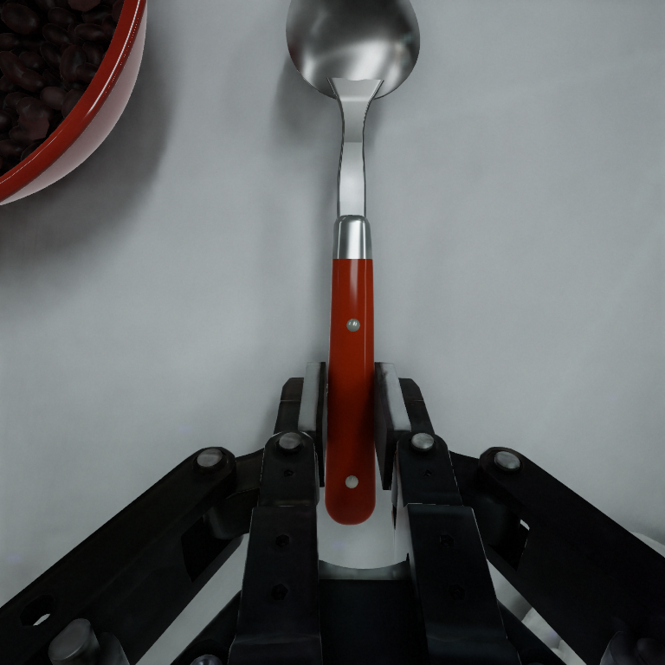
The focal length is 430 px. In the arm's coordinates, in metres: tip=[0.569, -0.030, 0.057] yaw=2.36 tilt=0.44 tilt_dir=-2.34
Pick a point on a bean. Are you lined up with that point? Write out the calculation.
Bean: pixel (8, 63)
Spot straight below the gripper: (347, 377)
Gap right in the image: about -0.113 m
Gap up in the image: about 0.108 m
Image right, in the arm's axes = (cos(yaw), sin(yaw)) = (cos(2.36), sin(2.36)) = (-0.710, 0.704)
Image up, in the arm's axes = (-sin(yaw), cos(yaw)) = (-0.704, -0.710)
Move = gap right * image right + gap up * image up = -0.113 * (-0.710, 0.704) + 0.108 * (-0.704, -0.710) = (0.004, -0.156) m
Target = tip + move = (0.569, -0.030) + (0.004, -0.156) = (0.573, -0.186) m
Distance to move = sqrt(0.004^2 + (-0.156)^2) = 0.156 m
Lined up (within 0.02 m)? 0.156 >= 0.02, so no
